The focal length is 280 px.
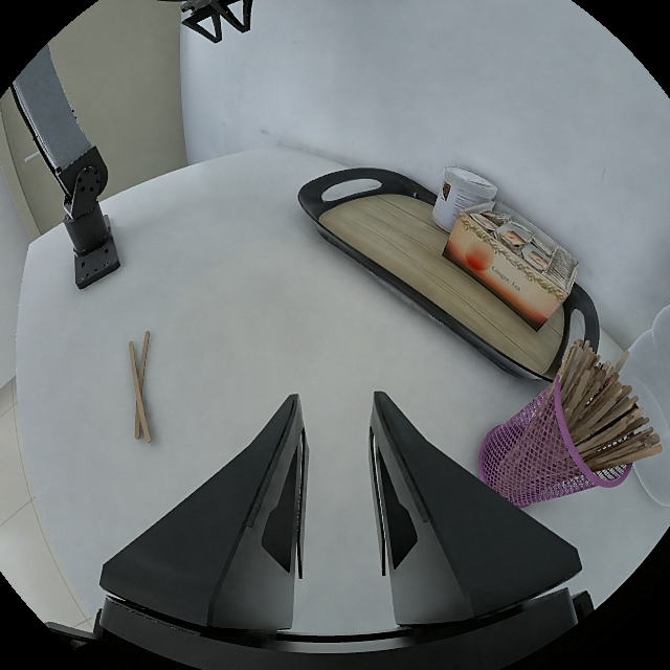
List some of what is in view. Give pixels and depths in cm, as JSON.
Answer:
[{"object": "purple mesh cup", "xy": [488, 450], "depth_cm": 19.7}]

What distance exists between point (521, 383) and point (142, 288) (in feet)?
1.41

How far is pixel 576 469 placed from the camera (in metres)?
0.13

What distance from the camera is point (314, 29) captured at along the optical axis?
0.37m

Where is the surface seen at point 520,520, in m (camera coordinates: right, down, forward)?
(0.031, 0.031, 0.032)

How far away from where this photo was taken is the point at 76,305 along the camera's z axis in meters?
0.24

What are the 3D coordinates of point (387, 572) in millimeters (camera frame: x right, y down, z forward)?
(35, 159, 140)

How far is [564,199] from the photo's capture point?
0.975 feet

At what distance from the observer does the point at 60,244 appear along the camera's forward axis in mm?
316

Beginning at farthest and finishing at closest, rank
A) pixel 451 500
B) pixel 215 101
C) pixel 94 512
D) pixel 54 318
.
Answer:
pixel 215 101 → pixel 54 318 → pixel 94 512 → pixel 451 500

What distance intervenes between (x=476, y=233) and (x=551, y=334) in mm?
165

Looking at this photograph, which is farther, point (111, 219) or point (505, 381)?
point (111, 219)

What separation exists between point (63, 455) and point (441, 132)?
0.67 metres

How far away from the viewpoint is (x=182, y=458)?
17.3 centimetres

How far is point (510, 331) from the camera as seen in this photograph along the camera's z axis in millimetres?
286

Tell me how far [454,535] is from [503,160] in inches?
19.88

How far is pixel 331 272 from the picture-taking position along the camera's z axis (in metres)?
0.32

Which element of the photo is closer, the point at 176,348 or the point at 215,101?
the point at 176,348
